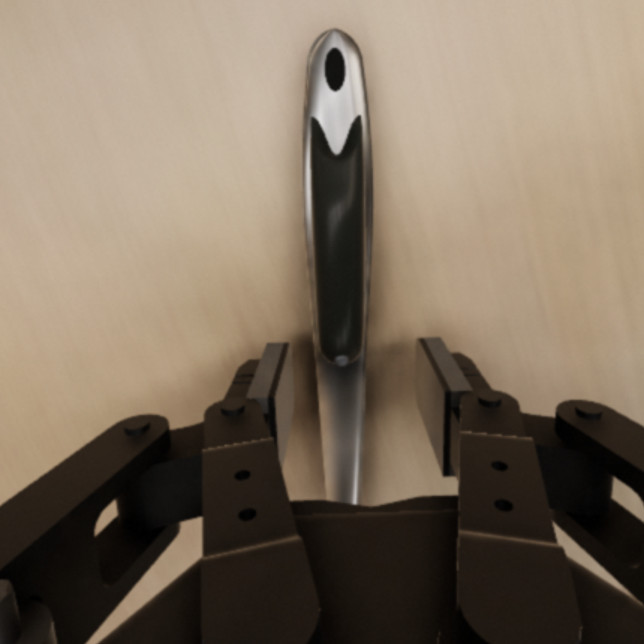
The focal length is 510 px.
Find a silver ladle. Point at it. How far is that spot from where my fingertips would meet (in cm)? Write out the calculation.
Where the fingertips would meet: at (355, 378), depth ≈ 14.9 cm
Silver ladle: at (339, 261), depth ≈ 14.0 cm
Forward = object depth − fingertip depth = 14.0 − 14.9 = -0.9 cm
Right of the fingertips ≈ -0.5 cm
Down from the fingertips ≈ -3.4 cm
Straight-line distance = √(forward² + right² + down²) = √((-0.9)² + (-0.5)² + (-3.4)²) = 3.6 cm
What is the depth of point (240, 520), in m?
0.069
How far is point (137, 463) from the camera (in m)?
0.093
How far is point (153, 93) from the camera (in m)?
0.147
